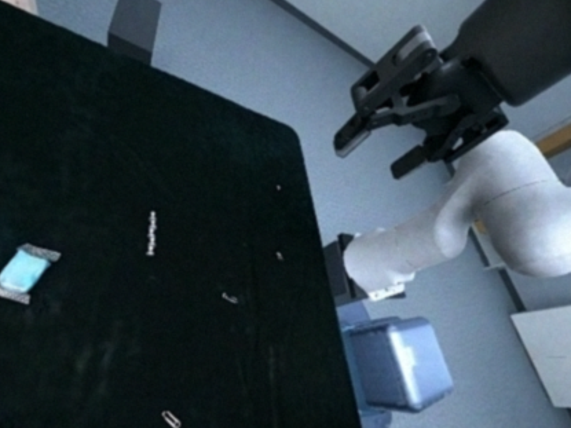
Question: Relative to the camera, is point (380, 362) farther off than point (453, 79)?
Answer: Yep.

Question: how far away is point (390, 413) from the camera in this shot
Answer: 37.9 inches.

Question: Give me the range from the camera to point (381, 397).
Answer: 23.0 inches.

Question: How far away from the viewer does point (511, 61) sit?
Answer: 6.8 inches.

